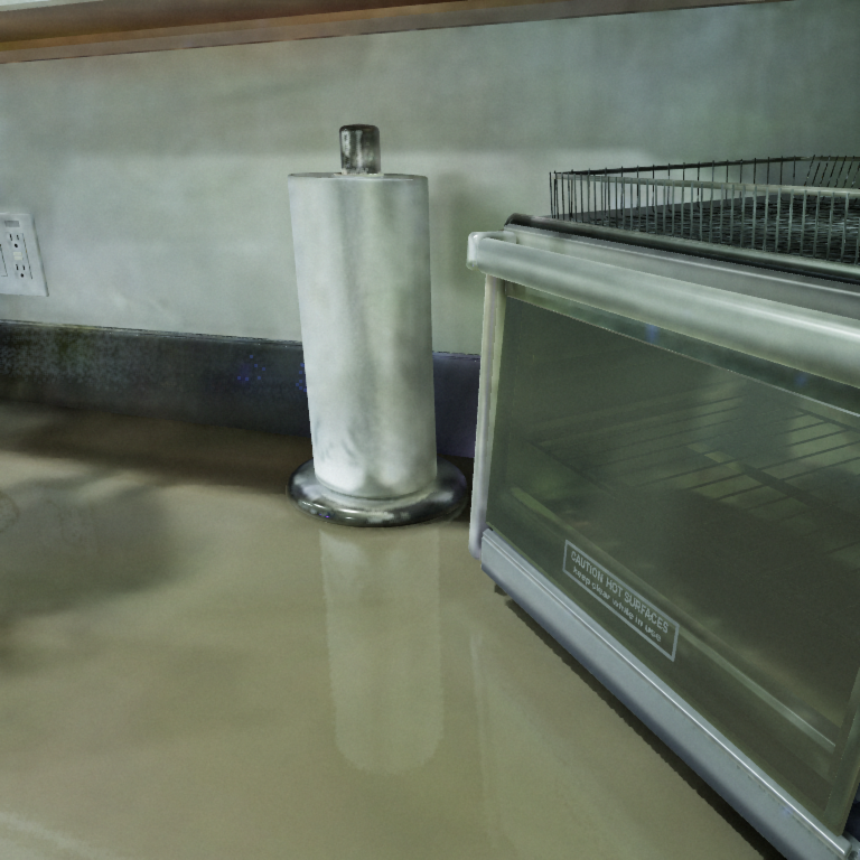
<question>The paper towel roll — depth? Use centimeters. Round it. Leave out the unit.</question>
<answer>64</answer>
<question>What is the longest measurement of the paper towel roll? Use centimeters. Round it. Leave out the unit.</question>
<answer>28</answer>
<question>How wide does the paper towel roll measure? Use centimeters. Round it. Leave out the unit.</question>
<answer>12</answer>
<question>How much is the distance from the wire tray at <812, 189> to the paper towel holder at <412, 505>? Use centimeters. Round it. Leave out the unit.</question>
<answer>47</answer>
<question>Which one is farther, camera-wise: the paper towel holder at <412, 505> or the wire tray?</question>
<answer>paper towel holder</answer>
